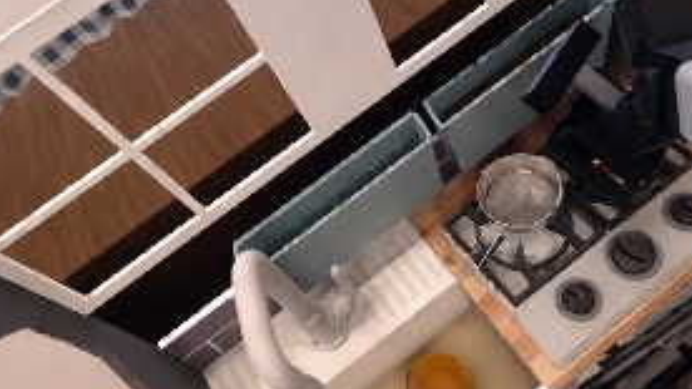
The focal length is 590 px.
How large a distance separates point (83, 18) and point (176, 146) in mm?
368

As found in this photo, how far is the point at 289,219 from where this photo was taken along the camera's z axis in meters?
0.649

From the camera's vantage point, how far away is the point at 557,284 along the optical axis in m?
0.652

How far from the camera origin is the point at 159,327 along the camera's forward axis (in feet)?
2.957

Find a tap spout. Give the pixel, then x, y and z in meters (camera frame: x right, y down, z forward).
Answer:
[289, 385], at (-0.044, 0.155, 0.497)

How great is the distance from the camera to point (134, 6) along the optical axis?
1.371ft

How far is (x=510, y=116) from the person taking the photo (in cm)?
68.5

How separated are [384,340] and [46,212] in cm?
39.8

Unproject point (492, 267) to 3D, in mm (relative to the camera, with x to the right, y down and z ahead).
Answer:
(174, 83, 688)

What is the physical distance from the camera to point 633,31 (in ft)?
1.538

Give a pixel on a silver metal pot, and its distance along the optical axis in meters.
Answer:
[530, 189], 0.695 meters

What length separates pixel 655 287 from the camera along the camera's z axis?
0.619 m

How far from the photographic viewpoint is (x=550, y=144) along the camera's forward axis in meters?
0.554

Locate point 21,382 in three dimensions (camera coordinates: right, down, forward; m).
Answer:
(-0.291, 0.168, 0.556)
